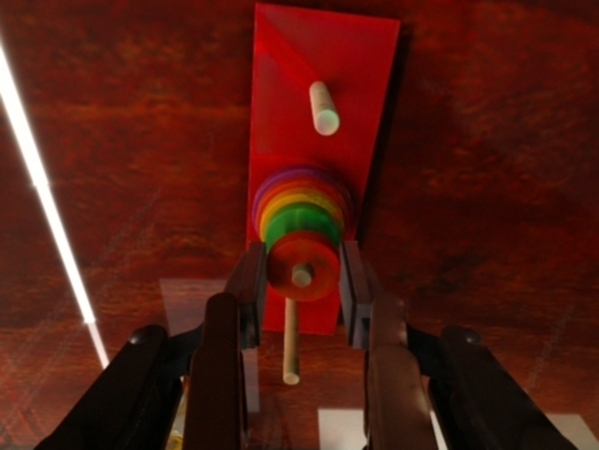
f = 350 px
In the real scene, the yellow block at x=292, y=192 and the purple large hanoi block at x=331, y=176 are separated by 0.024 metres, point to point.
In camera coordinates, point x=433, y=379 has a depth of 0.105 metres.
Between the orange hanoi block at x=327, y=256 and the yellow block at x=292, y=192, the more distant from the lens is the yellow block.
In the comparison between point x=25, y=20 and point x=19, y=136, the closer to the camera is point x=25, y=20.
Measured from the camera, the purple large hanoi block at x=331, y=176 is 0.171 metres away.
